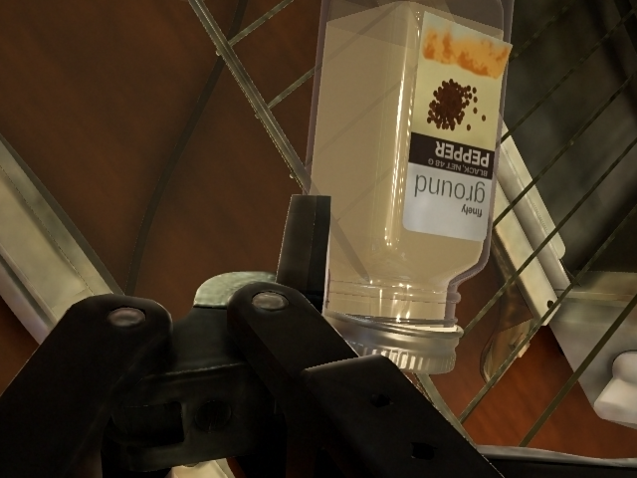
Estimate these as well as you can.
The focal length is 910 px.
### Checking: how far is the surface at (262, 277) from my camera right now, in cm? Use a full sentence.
In camera coordinates, the surface at (262, 277) has a depth of 14.0 cm.

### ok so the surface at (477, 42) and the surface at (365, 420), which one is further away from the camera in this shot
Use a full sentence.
Of the surface at (477, 42) and the surface at (365, 420), the one with the larger depth is the surface at (477, 42).

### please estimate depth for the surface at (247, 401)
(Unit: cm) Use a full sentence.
In camera coordinates, the surface at (247, 401) has a depth of 12.2 cm.

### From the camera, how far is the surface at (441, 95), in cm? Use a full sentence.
In this image, the depth of the surface at (441, 95) is roughly 24.2 cm.

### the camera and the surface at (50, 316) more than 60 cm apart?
no

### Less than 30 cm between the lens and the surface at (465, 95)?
yes

